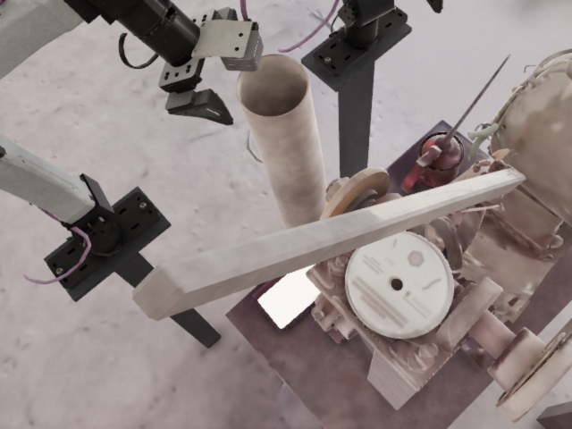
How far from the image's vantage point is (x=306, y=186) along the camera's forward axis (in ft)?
3.46

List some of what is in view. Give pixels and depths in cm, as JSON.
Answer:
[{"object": "machine wheel assembly", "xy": [509, 359], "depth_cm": 55.7}, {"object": "red oil can", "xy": [442, 154], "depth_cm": 91.5}, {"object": "white disc", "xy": [413, 301], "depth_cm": 59.7}, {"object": "long straight bar", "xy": [172, 283], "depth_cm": 26.1}]

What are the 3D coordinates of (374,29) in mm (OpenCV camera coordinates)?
(165, -345, 1045)

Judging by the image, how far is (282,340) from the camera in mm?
941

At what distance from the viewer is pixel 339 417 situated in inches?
34.67

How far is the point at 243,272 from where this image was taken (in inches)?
11.35

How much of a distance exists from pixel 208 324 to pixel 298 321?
703 millimetres

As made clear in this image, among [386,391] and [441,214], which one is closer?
[441,214]

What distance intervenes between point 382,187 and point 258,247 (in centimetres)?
40.6

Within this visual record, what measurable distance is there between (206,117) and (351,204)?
22.3cm

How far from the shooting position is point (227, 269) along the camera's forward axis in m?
0.28

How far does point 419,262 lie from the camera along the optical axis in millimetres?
592

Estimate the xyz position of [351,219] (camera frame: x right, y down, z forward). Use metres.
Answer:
(0.044, 0.003, 0.376)

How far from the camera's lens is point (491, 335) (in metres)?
0.58

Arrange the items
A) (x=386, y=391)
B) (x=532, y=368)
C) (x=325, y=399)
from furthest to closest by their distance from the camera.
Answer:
(x=325, y=399) → (x=386, y=391) → (x=532, y=368)

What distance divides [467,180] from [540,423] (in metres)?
1.35

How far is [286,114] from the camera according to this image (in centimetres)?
80.9

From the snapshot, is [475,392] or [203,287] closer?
[203,287]
